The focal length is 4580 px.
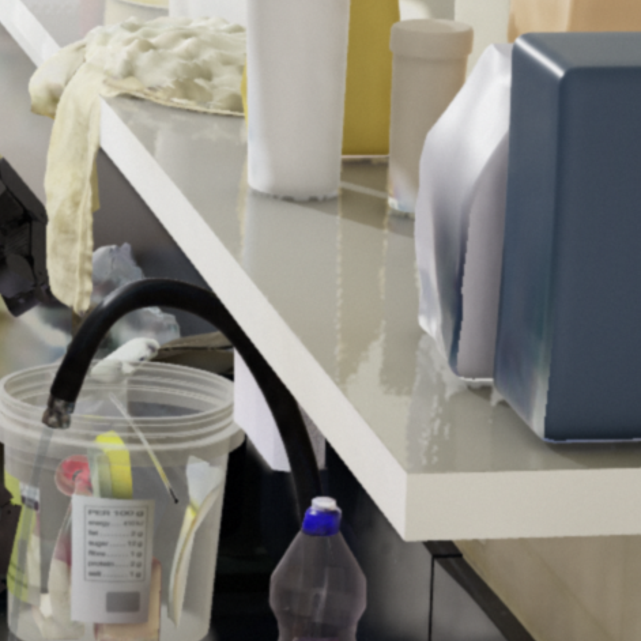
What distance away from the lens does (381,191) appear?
2515 millimetres

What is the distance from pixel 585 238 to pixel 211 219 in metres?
0.464

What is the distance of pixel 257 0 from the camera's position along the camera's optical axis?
2.473 meters

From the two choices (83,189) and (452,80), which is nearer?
(452,80)

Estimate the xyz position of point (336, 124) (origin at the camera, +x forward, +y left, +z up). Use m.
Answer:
(2.491, -0.009, 0.107)

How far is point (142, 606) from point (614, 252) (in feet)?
4.734

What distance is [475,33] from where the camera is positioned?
2.693m

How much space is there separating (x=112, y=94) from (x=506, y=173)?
2.195 feet

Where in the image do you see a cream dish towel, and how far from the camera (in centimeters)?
(208, 78), 272.6 centimeters

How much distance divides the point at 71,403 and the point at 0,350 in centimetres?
93.4

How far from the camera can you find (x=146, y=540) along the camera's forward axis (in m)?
3.390

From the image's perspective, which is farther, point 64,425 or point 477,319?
point 64,425

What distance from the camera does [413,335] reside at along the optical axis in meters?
2.210

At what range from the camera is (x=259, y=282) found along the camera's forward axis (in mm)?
2304

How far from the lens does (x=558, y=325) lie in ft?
6.600

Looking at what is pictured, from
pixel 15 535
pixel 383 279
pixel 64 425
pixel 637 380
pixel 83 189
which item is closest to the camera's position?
pixel 637 380

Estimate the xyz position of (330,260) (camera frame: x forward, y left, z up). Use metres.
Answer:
(2.354, -0.005, 0.031)

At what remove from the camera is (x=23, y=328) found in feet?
12.946
